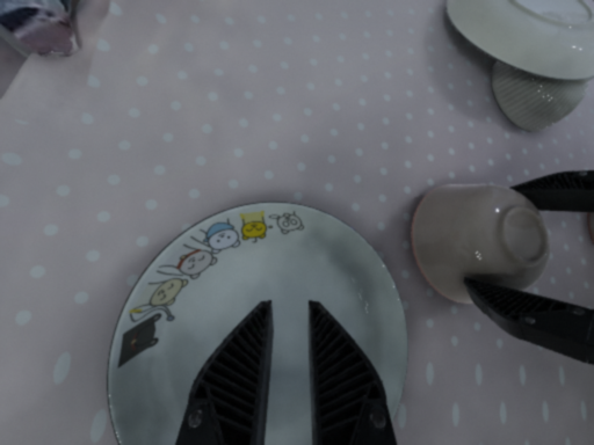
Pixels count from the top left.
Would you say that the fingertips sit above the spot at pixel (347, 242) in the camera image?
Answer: no
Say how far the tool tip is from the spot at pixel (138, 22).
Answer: around 27.5 cm
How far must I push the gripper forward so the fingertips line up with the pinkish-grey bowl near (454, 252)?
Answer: around 8.6 cm
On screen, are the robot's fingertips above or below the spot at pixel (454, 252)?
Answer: below
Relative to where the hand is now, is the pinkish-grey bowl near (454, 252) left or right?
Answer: right
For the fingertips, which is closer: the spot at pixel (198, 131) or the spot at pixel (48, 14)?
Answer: the spot at pixel (198, 131)
